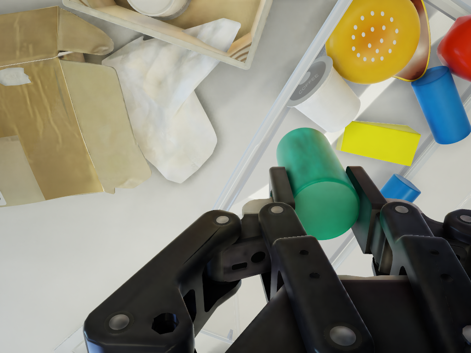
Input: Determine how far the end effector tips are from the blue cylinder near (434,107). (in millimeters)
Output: 195 mm
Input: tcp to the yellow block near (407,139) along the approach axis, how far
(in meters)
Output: 0.155 m
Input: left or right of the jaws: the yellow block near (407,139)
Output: Right
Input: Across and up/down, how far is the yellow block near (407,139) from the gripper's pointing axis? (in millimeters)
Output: 110 mm to the right, then 32 mm down
